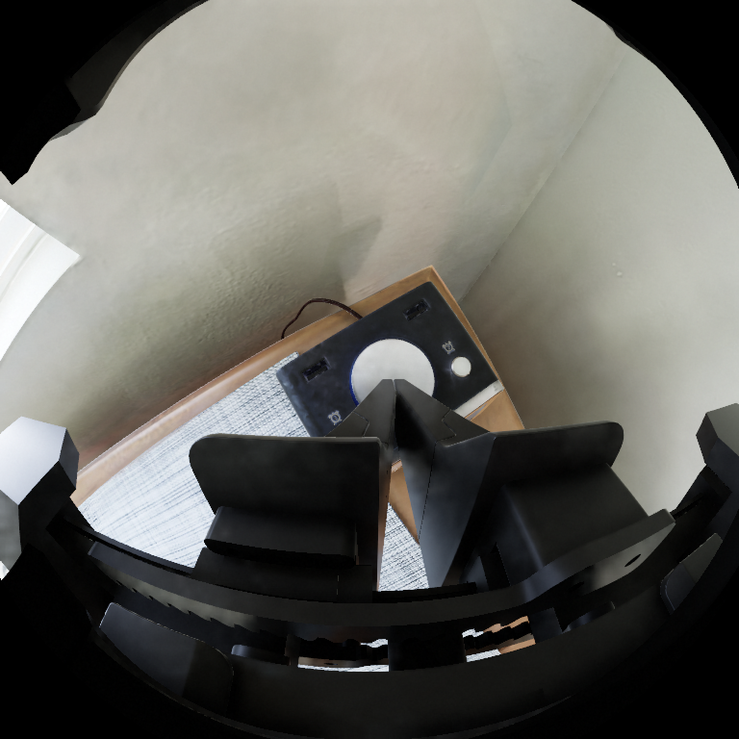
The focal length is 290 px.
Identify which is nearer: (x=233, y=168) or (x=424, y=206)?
(x=233, y=168)

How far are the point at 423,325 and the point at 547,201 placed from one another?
35.0cm

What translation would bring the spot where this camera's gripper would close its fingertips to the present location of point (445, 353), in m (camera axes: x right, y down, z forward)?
(0.029, -0.017, 0.029)

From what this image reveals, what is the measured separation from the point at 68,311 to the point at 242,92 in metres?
0.186

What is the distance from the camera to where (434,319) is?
5.65 inches

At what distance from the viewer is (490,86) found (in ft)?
0.414

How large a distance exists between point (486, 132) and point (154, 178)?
0.812 feet

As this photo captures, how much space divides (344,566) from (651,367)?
43.9cm

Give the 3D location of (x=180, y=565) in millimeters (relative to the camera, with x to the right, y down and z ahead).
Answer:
(-35, 36, 37)

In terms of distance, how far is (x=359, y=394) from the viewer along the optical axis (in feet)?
0.441

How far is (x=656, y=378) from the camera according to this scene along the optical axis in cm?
25.5

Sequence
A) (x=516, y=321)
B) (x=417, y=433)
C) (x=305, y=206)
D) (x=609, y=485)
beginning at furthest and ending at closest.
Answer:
(x=516, y=321)
(x=305, y=206)
(x=417, y=433)
(x=609, y=485)

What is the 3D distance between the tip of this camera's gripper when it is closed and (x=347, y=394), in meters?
0.032

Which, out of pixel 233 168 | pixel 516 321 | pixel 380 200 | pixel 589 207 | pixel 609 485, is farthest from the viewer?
pixel 516 321

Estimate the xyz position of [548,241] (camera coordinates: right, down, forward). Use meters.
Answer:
(0.268, -0.192, 0.351)

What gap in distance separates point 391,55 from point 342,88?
3.5 cm

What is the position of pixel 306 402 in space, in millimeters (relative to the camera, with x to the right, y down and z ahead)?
(-30, 16, 137)

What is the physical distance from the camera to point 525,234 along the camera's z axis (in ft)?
1.279

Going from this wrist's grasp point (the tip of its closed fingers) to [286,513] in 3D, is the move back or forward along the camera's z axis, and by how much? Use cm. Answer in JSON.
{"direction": "back", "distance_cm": 7.0}

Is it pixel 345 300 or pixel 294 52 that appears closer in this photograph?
pixel 294 52

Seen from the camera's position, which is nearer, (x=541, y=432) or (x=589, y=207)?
(x=541, y=432)

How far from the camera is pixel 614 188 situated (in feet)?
0.656

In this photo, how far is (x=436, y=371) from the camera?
0.456 ft

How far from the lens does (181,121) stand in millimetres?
82

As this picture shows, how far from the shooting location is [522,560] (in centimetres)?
2.9

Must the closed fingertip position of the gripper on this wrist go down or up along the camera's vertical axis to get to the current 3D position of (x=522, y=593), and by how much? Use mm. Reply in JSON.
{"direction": "down", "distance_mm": 18}

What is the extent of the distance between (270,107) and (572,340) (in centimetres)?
50.1
